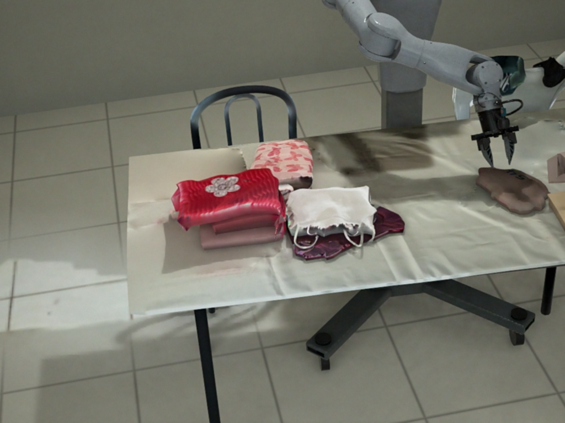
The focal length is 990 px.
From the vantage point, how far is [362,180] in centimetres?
294.0

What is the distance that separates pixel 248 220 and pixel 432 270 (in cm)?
51.3

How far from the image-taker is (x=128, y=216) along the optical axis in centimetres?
285.4

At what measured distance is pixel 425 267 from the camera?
2.591 m

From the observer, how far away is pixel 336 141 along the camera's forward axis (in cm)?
313.0

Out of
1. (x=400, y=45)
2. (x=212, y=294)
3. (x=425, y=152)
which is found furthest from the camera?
(x=425, y=152)

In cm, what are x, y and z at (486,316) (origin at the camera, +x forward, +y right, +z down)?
(338.3, 70.0, 36.1)

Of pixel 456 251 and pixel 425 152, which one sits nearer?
pixel 456 251

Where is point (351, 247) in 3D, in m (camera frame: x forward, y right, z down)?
(2.670, 0.188, 0.098)

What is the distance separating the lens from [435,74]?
2743 mm

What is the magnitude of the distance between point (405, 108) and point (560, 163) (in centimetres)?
65.7

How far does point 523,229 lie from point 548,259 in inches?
5.53

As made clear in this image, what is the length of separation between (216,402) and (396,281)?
2.299 ft

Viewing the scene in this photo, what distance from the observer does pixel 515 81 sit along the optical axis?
307.2 centimetres

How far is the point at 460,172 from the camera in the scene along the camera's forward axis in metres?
2.950

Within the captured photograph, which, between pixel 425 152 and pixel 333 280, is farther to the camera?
pixel 425 152

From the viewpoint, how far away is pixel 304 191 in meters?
2.800

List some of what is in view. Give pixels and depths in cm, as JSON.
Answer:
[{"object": "black cloth", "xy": [552, 69], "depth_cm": 309.2}, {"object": "white garment", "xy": [304, 220], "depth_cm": 269.7}, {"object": "black chair", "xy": [197, 112], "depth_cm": 308.4}, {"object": "red ribbed cloth", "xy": [225, 207], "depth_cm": 263.6}, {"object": "brown cloth", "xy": [522, 198], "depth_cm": 277.5}]
